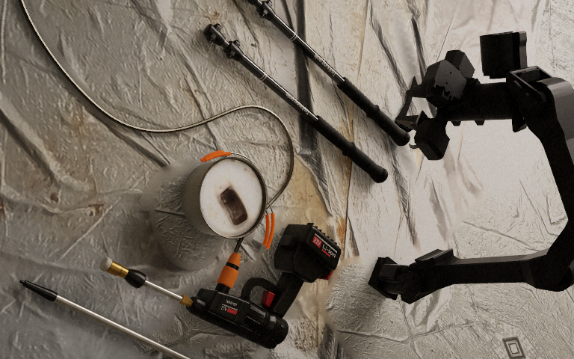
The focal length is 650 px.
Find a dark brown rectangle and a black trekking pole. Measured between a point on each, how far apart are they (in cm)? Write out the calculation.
Dark brown rectangle: pixel (229, 195), depth ≈ 99.9 cm
Black trekking pole: pixel (365, 164), depth ≈ 123.2 cm
Offset in the image plane ≈ 24.4 cm
Depth offset = 123.2 - 99.9 = 23.3 cm
Straight-line distance = √(offset in the image plane² + depth offset²) = √(24.4² + 23.3²) = 33.7 cm
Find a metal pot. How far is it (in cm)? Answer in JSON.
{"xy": [229, 173], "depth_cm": 100.5}
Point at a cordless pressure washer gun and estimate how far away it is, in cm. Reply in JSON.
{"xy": [238, 315], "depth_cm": 101.0}
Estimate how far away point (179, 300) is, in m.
0.974
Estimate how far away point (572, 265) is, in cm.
94.0
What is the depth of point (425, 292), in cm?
116.0
